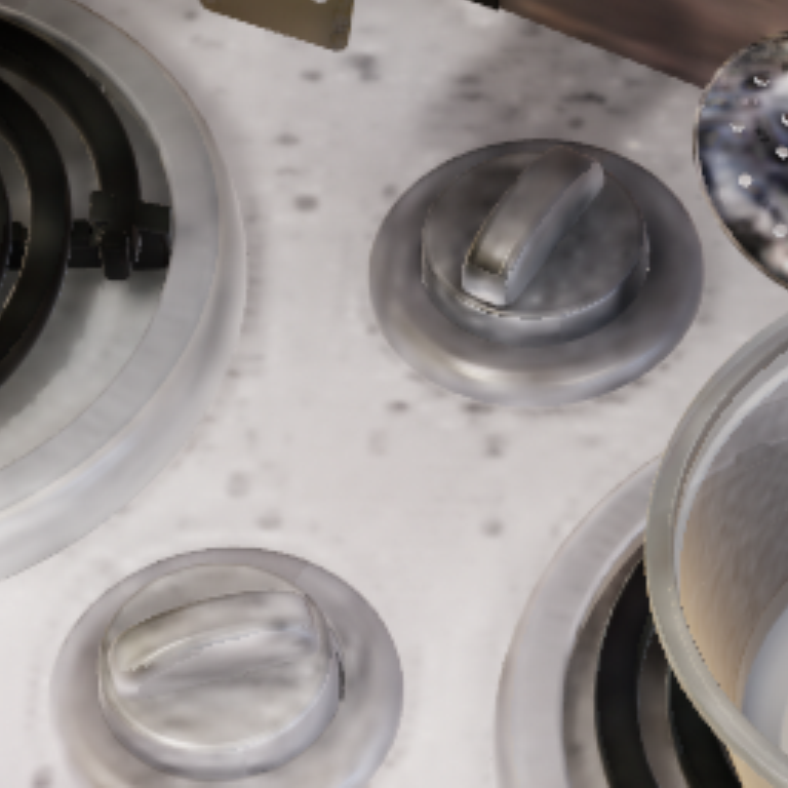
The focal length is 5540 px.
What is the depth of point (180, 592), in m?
0.856
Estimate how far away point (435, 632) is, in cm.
86.3
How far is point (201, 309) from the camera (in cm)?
89.3
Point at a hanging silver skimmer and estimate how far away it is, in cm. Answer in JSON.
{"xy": [764, 109], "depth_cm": 82.5}
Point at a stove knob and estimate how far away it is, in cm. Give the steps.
Position in the image: (195, 691)
Endpoints: (99, 671), (338, 671)
Apparent size = 338 - 99 = 239 px
Physical size ≈ 3.7 cm
Distance = focal length * physical size / apparent size = 5540 * 3.7 / 239 = 85.8 cm
